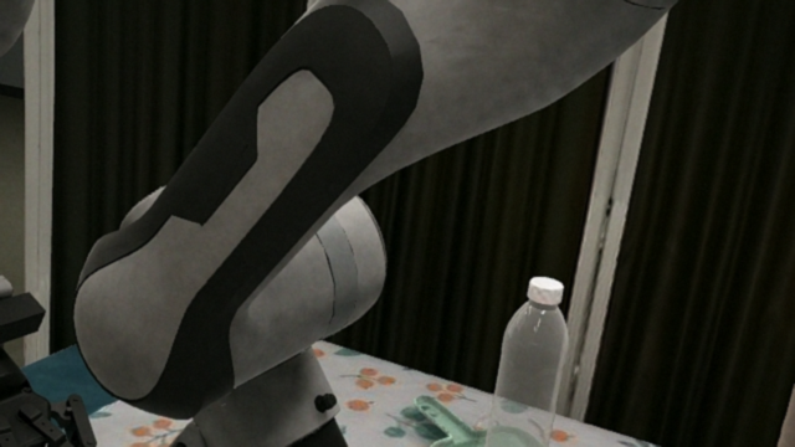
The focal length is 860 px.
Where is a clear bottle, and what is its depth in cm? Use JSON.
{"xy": [533, 364], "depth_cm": 74.8}
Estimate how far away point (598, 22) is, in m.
0.316
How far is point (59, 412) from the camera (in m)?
0.754
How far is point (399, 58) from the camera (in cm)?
31.4
